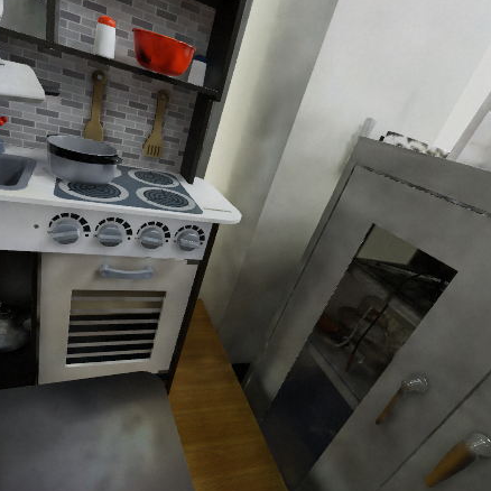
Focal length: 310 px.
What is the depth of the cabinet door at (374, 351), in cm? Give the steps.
Actual span ≈ 43.8 cm
Edges: (285, 308), (467, 397)
Span in the image = √((467 − 285)² + (397 − 308)²) = 203 px
Distance = focal length × actual span / span in the image = 310 × 43.8 / 203 = 66.9 cm
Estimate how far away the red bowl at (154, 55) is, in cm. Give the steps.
Actual span ≈ 9.9 cm
Edges: (133, 46), (189, 62)
Span in the image = √((189 − 133)² + (62 − 46)²) = 58 px
Distance = focal length × actual span / span in the image = 310 × 9.9 / 58 = 52.9 cm
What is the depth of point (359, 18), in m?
0.703
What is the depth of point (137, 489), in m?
0.216
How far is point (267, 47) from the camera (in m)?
0.914
